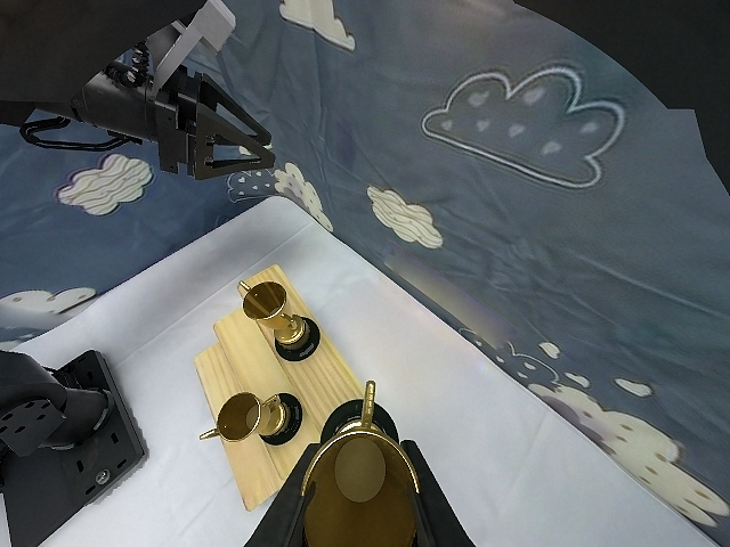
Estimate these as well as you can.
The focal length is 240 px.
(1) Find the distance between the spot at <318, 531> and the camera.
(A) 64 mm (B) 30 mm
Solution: A
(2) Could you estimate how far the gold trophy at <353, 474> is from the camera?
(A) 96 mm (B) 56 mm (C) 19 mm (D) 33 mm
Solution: A
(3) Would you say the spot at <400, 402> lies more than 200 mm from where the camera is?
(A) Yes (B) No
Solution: A
